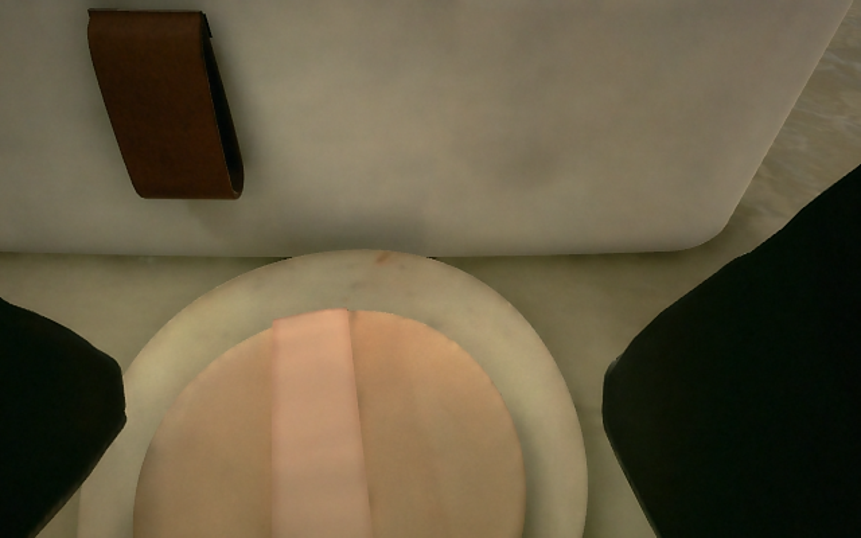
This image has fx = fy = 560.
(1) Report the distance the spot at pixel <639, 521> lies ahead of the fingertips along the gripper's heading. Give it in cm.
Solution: 0.9 centimeters
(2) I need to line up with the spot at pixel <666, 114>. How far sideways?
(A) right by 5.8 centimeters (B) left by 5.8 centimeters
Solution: (A) right by 5.8 centimeters
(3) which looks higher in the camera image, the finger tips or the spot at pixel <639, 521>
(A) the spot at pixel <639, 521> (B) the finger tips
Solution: (B) the finger tips
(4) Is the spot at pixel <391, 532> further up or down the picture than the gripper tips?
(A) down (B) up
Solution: (A) down
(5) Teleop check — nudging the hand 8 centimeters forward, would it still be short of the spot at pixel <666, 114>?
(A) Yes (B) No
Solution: (B) No
